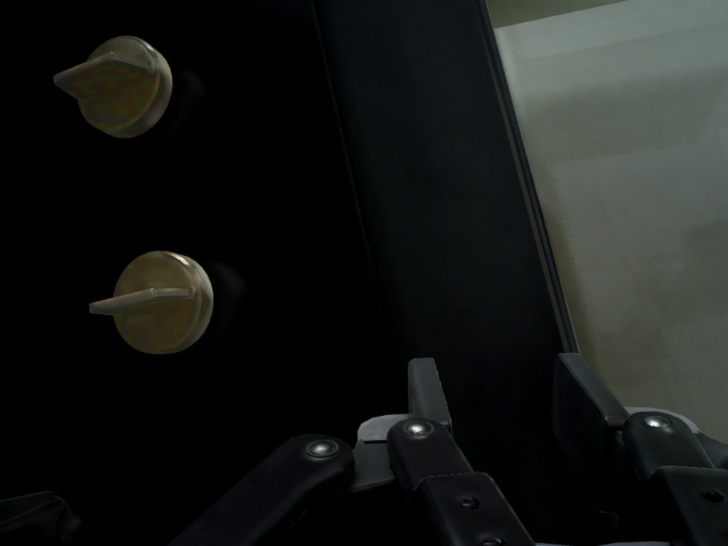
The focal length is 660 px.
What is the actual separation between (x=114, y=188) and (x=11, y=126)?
0.230 ft

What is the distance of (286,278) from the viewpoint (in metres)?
0.258

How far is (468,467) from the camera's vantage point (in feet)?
0.359

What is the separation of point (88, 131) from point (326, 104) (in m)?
0.116

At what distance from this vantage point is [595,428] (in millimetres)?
136

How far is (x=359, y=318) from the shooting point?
0.810 feet

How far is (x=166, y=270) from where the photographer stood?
25.5 cm

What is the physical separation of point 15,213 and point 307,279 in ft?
0.502

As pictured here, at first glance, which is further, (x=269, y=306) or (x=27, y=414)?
(x=27, y=414)

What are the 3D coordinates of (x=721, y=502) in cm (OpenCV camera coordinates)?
(4.9, 3.2, 9.1)

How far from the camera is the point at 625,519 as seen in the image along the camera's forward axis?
125mm

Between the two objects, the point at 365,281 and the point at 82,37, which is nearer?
the point at 365,281

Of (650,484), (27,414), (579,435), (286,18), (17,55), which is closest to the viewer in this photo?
(650,484)

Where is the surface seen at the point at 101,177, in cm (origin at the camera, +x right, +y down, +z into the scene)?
(-11.6, -4.2, 29.3)

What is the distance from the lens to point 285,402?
0.833 ft

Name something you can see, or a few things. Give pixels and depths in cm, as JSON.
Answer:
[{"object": "knob", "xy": [170, 321], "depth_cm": 25.3}]

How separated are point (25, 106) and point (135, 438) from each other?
165mm

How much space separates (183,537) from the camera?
0.095 meters
